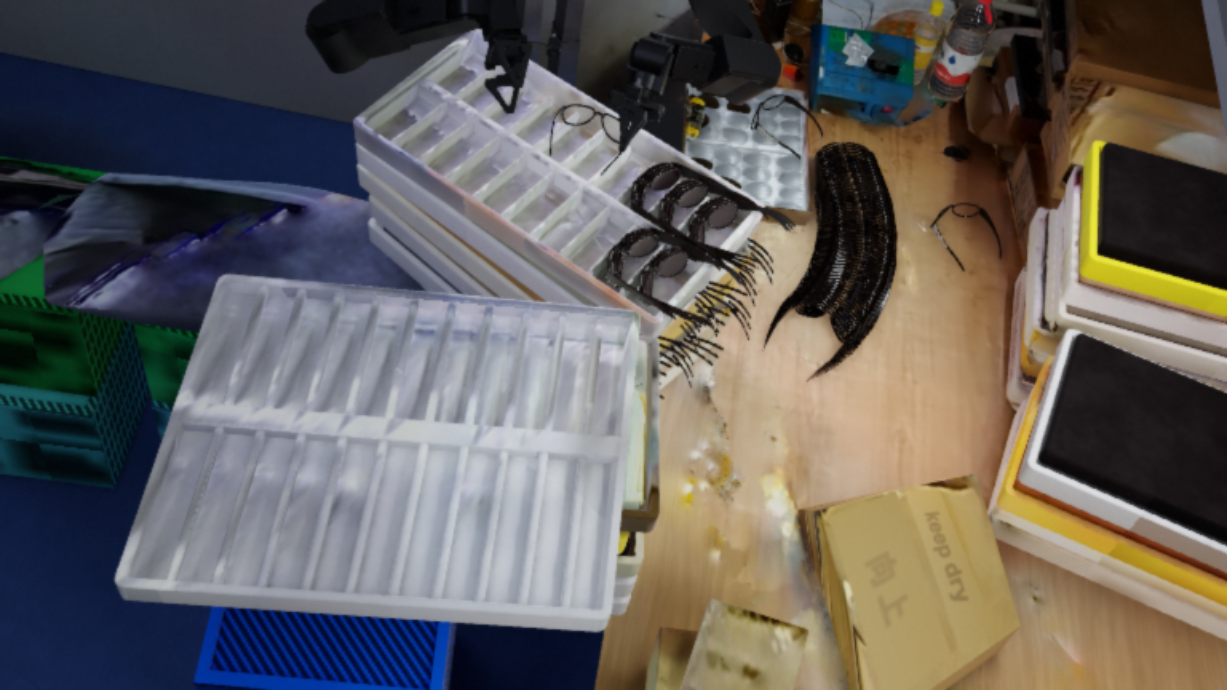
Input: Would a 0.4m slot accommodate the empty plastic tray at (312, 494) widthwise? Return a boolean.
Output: false
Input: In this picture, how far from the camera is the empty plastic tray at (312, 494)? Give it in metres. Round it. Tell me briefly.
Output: The camera is 2.0m from the empty plastic tray at (312, 494).
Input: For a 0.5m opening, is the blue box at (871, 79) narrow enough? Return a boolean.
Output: true
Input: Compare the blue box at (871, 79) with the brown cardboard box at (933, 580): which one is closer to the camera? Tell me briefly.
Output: The brown cardboard box, it seems.
